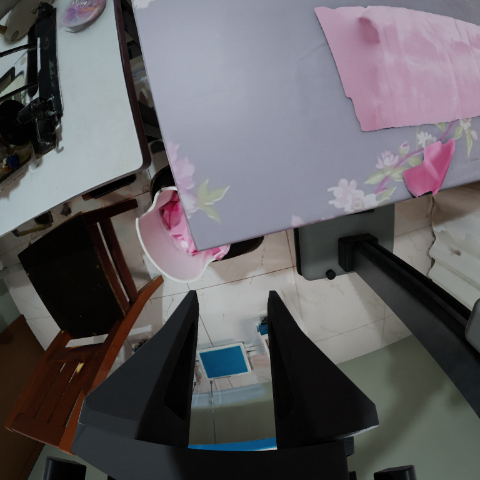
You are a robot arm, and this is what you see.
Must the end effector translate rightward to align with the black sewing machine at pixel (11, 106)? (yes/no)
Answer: no
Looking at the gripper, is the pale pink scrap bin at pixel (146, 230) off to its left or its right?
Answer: Left, as far as I can tell.
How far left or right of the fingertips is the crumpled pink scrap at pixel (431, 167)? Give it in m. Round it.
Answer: My estimate is 0.16 m right.
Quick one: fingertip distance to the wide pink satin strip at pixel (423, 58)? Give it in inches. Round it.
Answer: About 10 in from the wide pink satin strip at pixel (423, 58).
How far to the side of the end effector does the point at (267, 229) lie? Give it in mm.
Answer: From here, 23 mm right.
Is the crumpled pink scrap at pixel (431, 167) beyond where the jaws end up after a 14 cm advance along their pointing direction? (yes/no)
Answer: no
